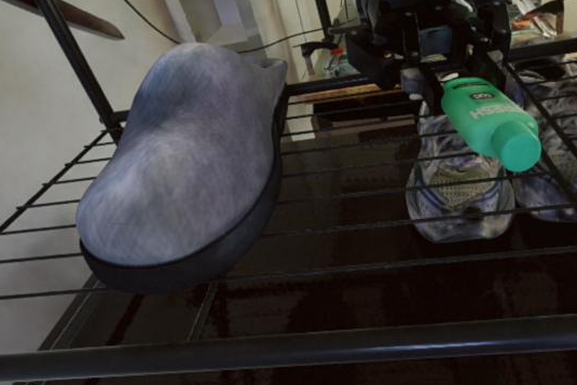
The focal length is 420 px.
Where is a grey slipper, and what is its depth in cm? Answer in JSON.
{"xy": [219, 166], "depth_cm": 21.4}
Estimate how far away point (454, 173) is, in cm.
39.6
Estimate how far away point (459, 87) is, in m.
0.27
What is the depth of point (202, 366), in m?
0.17
